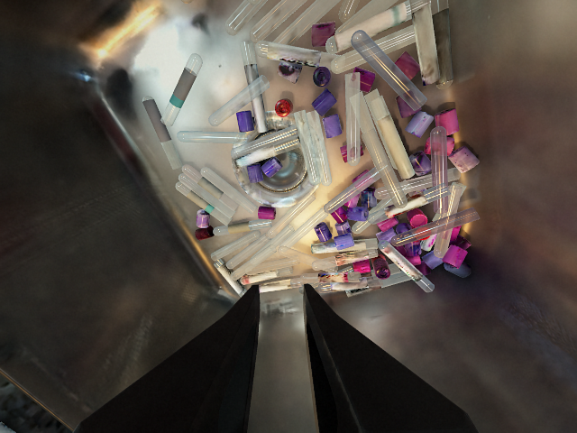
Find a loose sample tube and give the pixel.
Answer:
(415, 186)

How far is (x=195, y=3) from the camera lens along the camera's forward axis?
8.06 inches

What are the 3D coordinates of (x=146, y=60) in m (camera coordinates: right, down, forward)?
(-0.143, -0.157, 0.232)

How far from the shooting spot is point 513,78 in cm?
15.2

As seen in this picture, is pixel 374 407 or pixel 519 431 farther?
pixel 519 431

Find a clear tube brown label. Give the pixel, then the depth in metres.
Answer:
(171, 157), 0.260 metres

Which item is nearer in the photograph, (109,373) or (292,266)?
(109,373)

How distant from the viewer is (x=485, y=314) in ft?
0.68

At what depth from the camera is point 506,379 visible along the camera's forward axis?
0.17m

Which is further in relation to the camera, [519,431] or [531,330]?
[531,330]

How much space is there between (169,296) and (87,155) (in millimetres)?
177

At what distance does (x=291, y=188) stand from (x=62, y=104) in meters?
0.25

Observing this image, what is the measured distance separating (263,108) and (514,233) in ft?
0.84

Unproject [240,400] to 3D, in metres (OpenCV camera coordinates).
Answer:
(-0.017, 0.064, 0.080)

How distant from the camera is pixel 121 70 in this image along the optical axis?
24.0 cm

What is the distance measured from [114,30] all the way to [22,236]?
202mm

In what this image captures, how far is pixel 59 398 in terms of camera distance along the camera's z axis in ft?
0.56

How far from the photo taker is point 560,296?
0.533ft

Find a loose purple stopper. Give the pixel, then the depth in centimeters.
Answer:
[354,213], 24.8 centimeters

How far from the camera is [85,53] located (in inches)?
9.13
